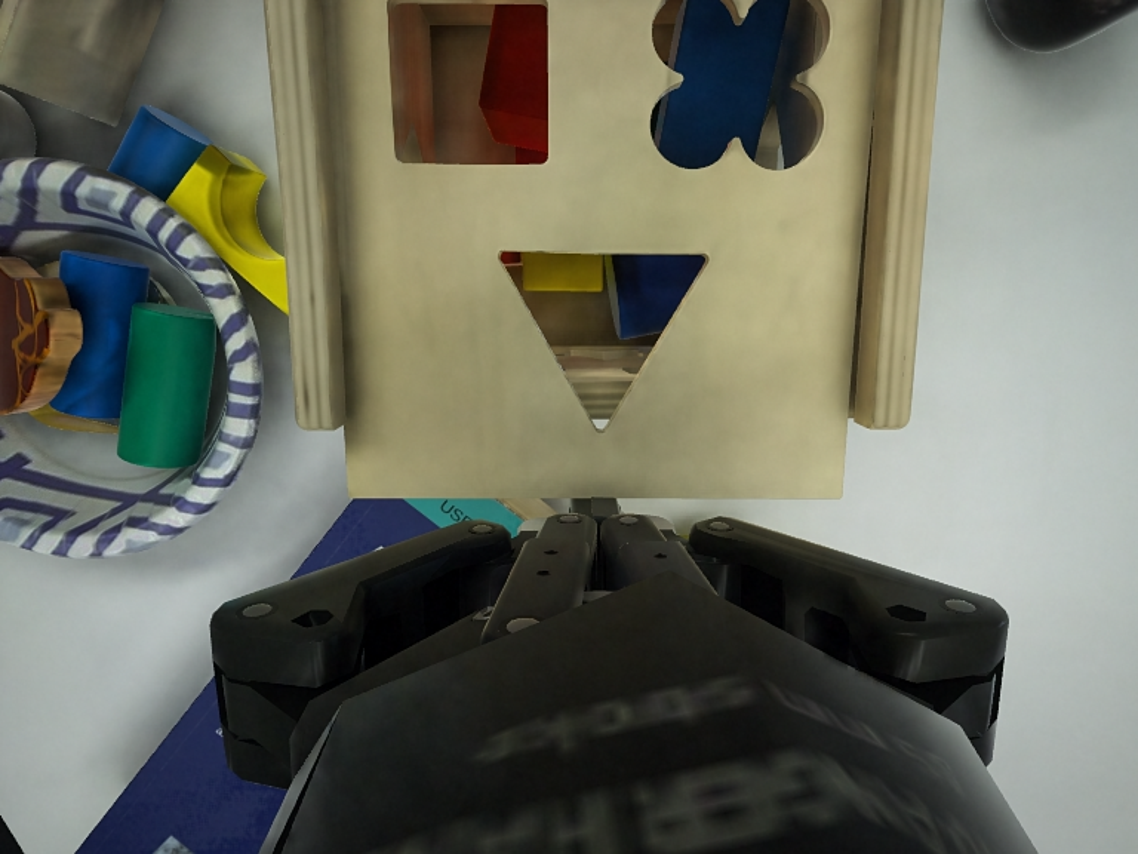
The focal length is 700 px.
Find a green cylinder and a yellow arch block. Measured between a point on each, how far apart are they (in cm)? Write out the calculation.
Green cylinder: pixel (171, 412), depth ≈ 26.9 cm
Yellow arch block: pixel (234, 193), depth ≈ 26.7 cm
Offset in the image plane ≈ 8.7 cm
Depth offset = 26.9 − 26.7 = 0.2 cm
Straight-line distance = √(offset in the image plane² + depth offset²) = √(8.7² + 0.2²) = 8.7 cm
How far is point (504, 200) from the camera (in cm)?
16.0
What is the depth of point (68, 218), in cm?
27.0
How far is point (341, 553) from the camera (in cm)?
27.0
